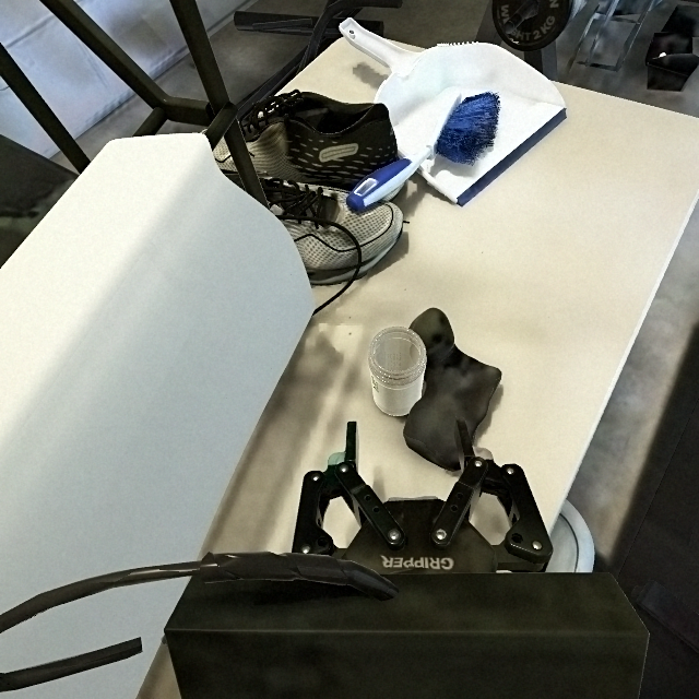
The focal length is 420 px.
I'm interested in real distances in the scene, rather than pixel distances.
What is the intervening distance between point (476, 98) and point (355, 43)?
197mm

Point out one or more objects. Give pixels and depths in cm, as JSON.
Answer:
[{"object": "clear bottle", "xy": [394, 378], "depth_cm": 32.6}, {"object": "black wire rack", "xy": [218, 123], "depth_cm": 24.3}, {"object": "blue hand brush", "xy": [455, 128], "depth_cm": 51.5}]

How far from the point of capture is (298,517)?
0.248 metres

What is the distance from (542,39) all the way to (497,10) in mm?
110

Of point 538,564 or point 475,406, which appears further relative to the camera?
point 475,406

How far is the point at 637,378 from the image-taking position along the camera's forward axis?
1.279 metres

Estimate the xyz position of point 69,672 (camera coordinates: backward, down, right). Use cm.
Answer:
(-12.7, 9.8, -8.5)

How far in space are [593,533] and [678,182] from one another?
943 mm

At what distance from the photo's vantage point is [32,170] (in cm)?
121.3

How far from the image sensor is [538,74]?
57.3cm

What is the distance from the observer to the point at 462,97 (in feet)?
2.019

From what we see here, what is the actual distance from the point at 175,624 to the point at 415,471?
27.9 centimetres

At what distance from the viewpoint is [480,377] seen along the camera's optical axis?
38.3cm

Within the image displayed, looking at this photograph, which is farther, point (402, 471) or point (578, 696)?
point (402, 471)

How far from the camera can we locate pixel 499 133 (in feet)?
1.859

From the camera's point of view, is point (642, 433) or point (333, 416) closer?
point (333, 416)

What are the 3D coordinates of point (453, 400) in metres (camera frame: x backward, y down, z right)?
(-0.378, 0.046, 0.095)

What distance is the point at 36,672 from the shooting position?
12.3cm
